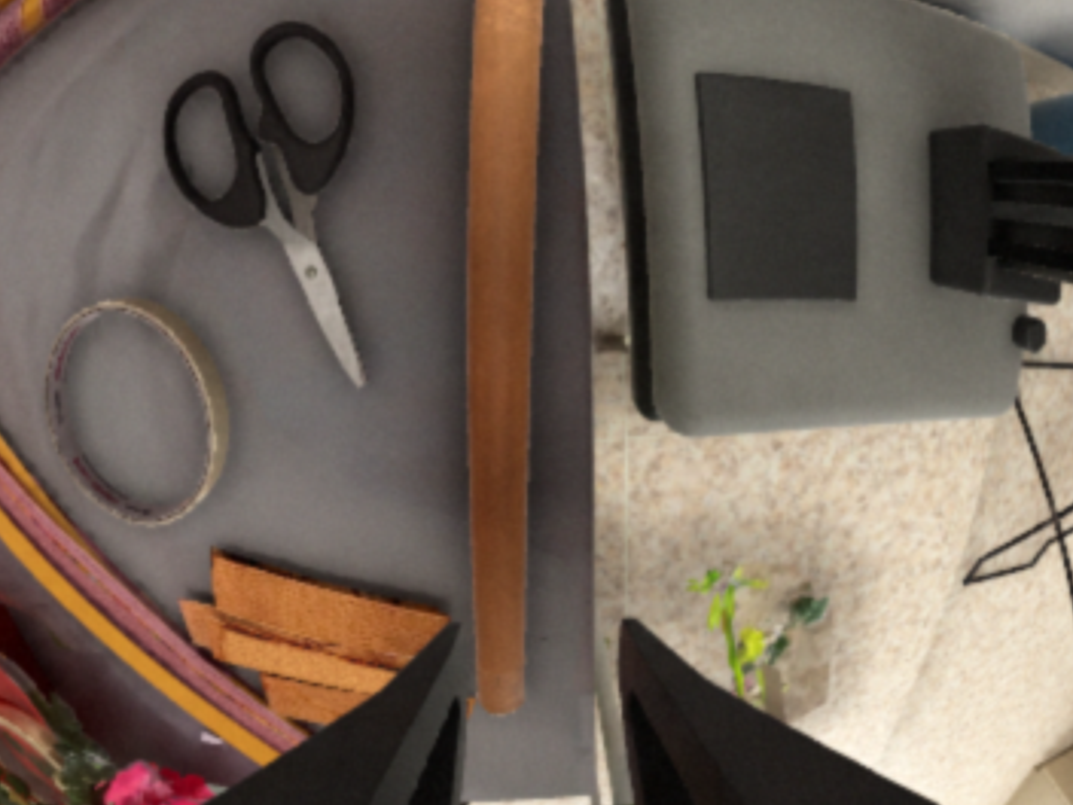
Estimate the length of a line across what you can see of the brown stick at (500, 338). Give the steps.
Physical size ≈ 1.7 cm
Edge pixels: (466, 337), (529, 339)
Size in pixels = √((529 − 466)² + (339 − 337)²) = 63 px
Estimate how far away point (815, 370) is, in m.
0.468
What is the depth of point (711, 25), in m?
0.338
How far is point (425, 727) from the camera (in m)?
0.071
